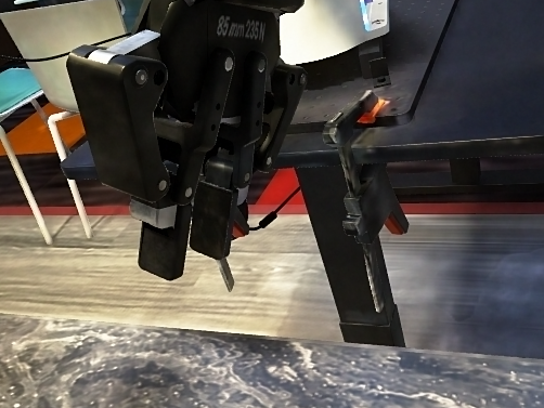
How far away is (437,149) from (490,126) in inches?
2.18

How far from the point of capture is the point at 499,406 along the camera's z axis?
8.41 inches

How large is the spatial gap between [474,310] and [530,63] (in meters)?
0.880

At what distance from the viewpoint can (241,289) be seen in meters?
1.718

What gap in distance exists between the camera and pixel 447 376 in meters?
0.232

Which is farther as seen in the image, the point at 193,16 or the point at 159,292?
the point at 159,292

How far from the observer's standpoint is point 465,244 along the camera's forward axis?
1.602m

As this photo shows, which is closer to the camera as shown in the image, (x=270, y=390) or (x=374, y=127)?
(x=270, y=390)

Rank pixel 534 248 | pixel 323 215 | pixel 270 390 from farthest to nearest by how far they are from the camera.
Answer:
1. pixel 534 248
2. pixel 323 215
3. pixel 270 390

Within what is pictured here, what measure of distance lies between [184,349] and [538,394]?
0.527 feet

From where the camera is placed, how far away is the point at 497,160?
1.895 m

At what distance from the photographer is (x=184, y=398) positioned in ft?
0.862

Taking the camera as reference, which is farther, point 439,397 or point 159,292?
point 159,292

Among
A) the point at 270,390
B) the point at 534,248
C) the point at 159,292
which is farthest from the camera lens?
the point at 159,292

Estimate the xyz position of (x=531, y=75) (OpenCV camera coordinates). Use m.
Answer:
(0.280, -0.140, 0.621)

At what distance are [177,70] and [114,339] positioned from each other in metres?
0.149

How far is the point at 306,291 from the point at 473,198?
59.6 cm

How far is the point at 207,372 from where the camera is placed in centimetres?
27.2

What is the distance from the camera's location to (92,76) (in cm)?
21.3

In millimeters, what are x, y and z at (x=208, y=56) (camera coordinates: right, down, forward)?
(-25, -60, 245)

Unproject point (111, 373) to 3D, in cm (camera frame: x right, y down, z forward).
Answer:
(-7.7, 8.2, 29.0)

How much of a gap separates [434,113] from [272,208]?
1434 millimetres

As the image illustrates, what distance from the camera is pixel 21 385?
30.1 cm
